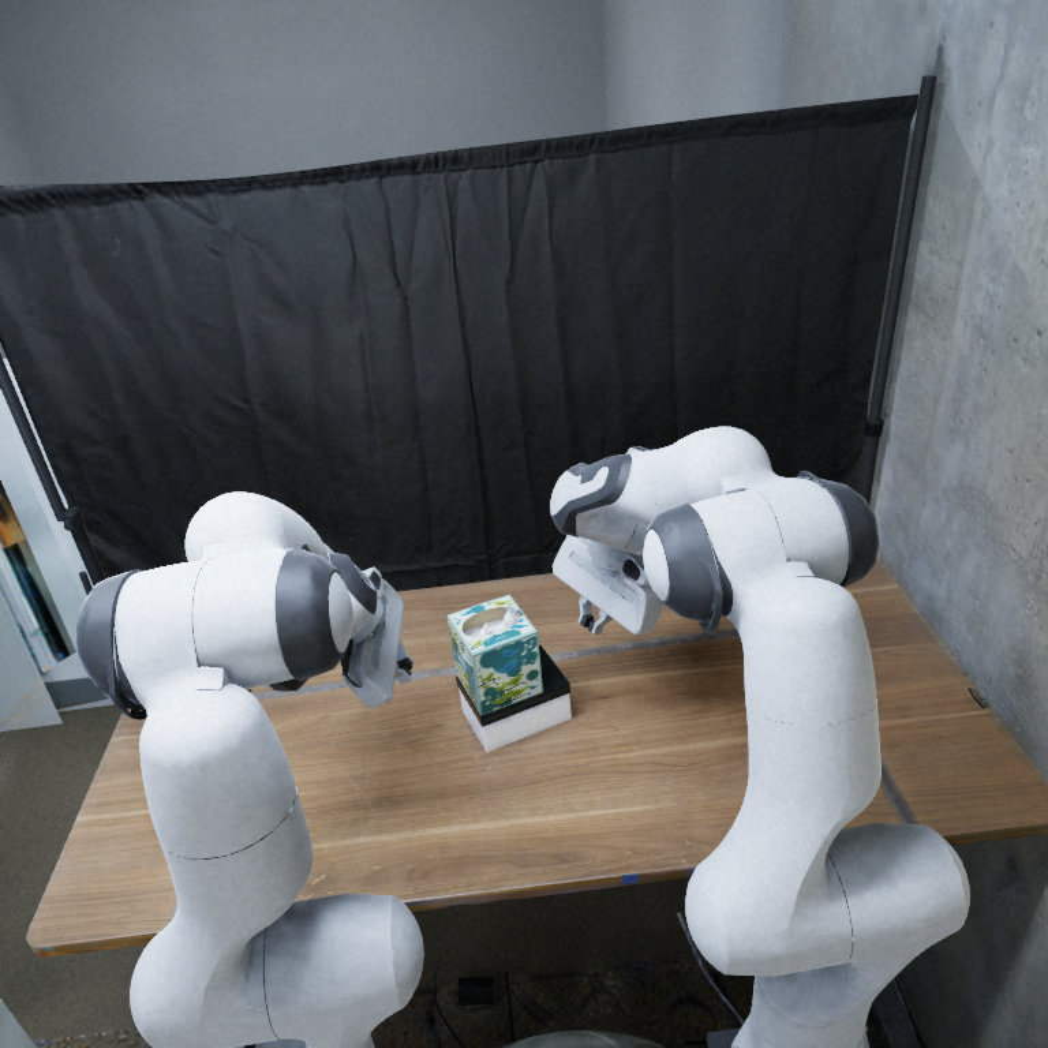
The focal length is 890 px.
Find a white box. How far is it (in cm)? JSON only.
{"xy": [491, 732], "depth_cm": 144.9}
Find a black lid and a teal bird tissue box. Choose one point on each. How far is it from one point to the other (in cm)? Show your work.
Black lid: at (553, 691), depth ≈ 146.3 cm
Teal bird tissue box: at (519, 674), depth ≈ 141.5 cm
Gap across the image ≈ 6.6 cm
Depth gap = 146.3 − 141.5 = 4.8 cm
Total distance = √(gap across the image² + depth gap²) = √(6.6² + 4.8²) = 8.2 cm
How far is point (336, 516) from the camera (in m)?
1.75
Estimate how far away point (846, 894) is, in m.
0.77
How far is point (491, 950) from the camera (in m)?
2.11
